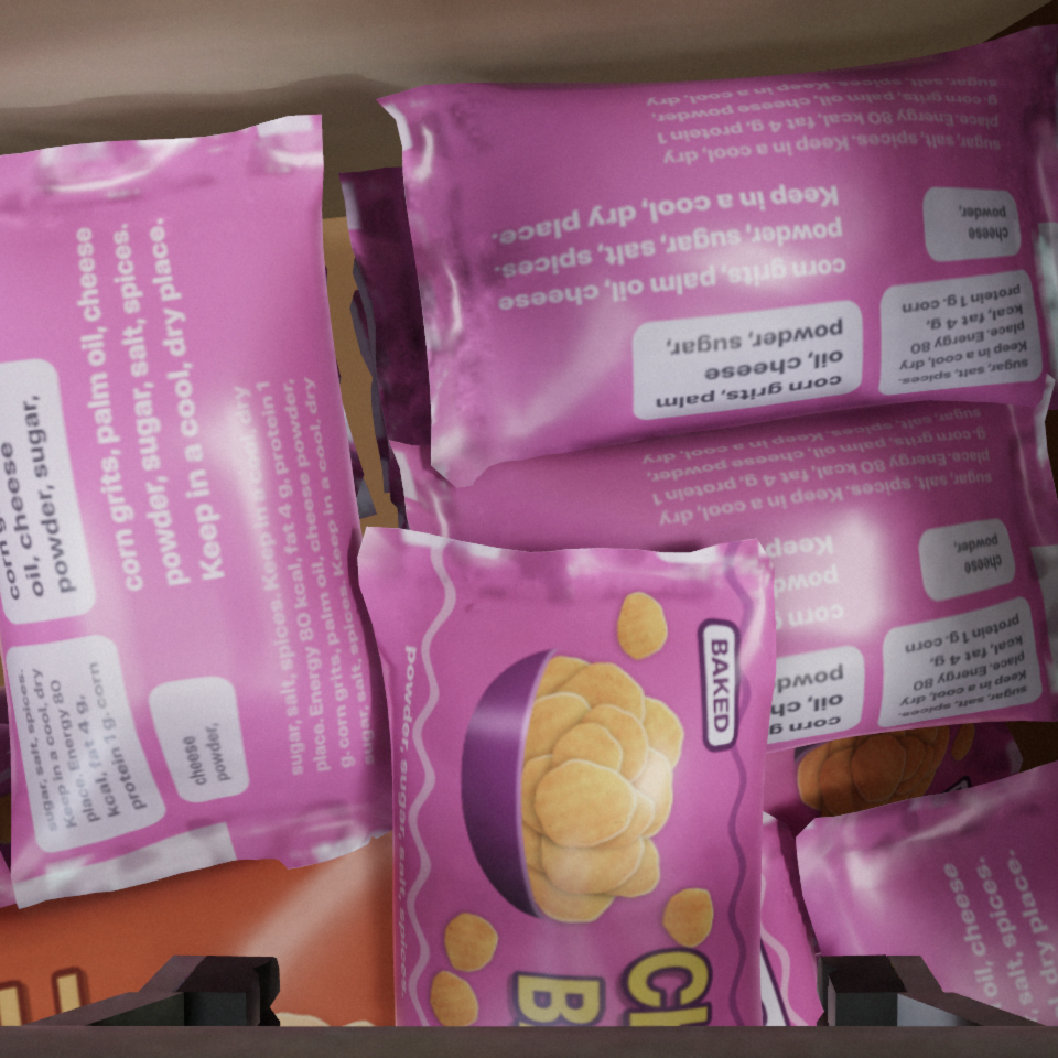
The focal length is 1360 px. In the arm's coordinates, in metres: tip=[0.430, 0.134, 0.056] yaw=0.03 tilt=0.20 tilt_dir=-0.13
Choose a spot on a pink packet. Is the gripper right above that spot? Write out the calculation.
Pink packet: pixel (556, 844)
Spot straight below the gripper: (527, 941)
Offset right in the picture ≈ 0.004 m
Offset up in the picture ≈ 0.018 m
Picture right, in the arm's axes = (cos(yaw), sin(yaw)) = (cos(0.03), sin(0.03)) = (1.000, 0.030)
Picture up, in the arm's axes = (-sin(yaw), cos(yaw)) = (-0.030, 1.000)
Move = offset right * picture right + offset up * picture up = 0.004 * (1.000, 0.030) + 0.018 * (-0.030, 1.000) = (0.003, 0.018) m
Goal = tip + move = (0.430, 0.134) + (0.003, 0.018) = (0.433, 0.152) m
Length of the move = sqrt(0.003^2 + 0.018^2) = 0.018 m
Lined up (within 0.02 m)? 0.018 < 0.02, so yes
